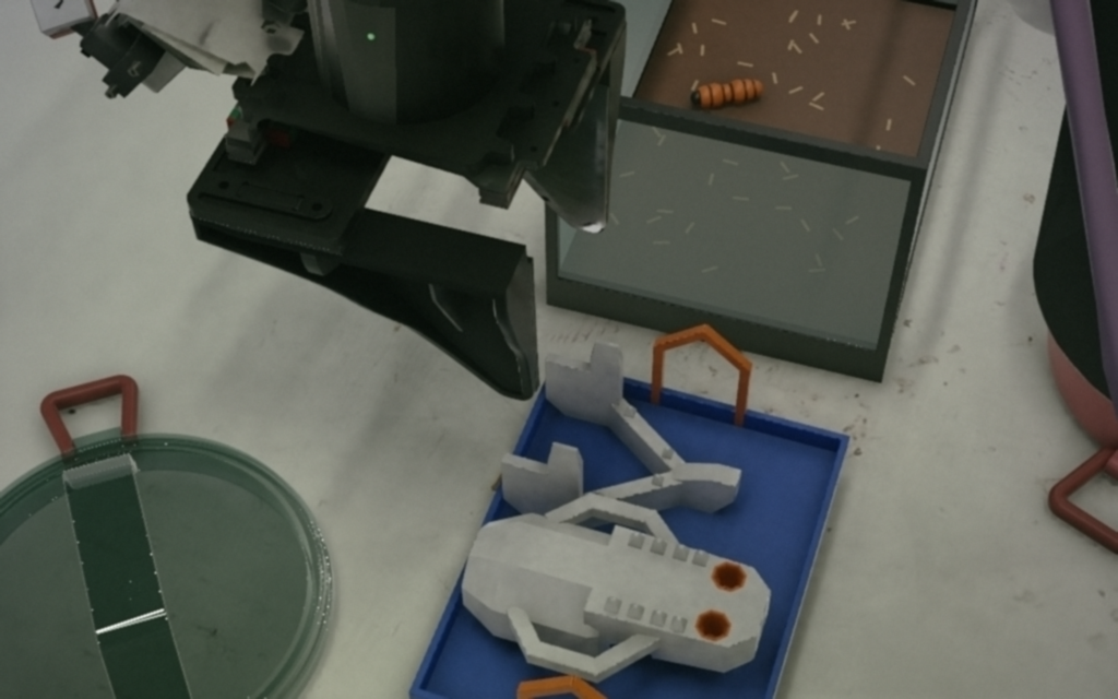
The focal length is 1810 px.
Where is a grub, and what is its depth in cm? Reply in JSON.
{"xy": [750, 87], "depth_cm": 81.6}
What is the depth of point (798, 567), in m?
0.668
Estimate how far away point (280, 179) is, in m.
0.549
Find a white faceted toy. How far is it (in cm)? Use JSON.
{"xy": [577, 616], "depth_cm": 61.6}
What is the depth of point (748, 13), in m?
0.861
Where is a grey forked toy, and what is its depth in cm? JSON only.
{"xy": [548, 487], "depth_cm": 66.2}
